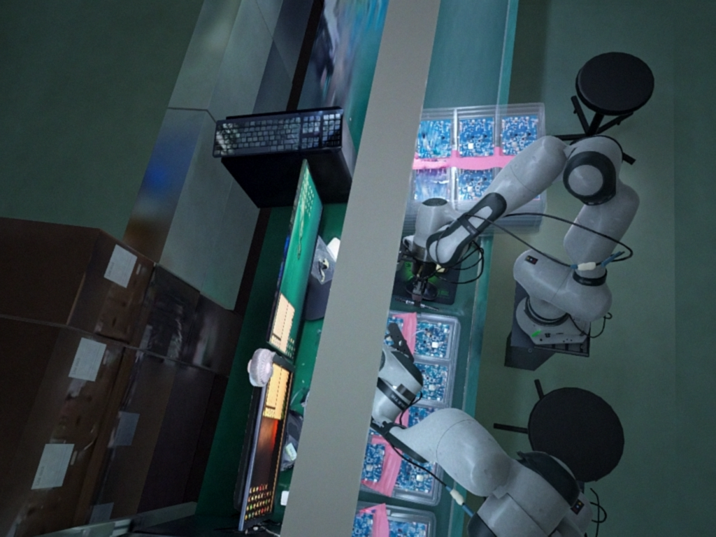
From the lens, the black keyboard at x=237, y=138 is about 1.6m away.
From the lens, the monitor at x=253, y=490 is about 1.3m away.
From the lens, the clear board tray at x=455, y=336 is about 1.6m away.
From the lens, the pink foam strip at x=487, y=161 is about 1.6m away.
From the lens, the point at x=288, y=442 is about 1.6m away.
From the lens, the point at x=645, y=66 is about 2.2m away.
